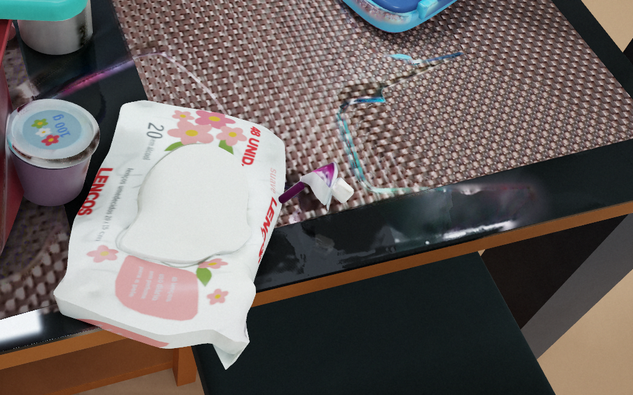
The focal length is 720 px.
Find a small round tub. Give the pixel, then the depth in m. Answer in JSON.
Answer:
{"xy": [66, 187], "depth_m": 0.503}

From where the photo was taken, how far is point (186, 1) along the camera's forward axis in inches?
26.56

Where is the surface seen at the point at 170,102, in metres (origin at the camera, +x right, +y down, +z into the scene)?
(-0.122, -0.080, 0.599)

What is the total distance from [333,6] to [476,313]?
43.7 cm

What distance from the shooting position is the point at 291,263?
1.741ft

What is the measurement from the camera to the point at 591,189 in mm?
627

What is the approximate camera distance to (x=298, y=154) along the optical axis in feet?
1.937

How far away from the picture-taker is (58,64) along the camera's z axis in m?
0.604

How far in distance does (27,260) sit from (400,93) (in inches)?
13.63

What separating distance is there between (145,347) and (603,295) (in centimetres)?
77.4

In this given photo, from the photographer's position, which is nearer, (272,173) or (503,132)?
(272,173)

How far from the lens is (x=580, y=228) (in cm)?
96.6

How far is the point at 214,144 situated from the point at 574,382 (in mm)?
1095

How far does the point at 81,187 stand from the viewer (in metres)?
0.528

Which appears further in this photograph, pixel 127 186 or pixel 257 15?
pixel 257 15

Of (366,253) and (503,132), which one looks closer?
(366,253)

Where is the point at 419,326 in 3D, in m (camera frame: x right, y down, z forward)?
(0.127, 0.160, 0.888)

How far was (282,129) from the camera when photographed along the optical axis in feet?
1.979

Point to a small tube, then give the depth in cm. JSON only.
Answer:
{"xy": [342, 190], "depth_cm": 52.3}
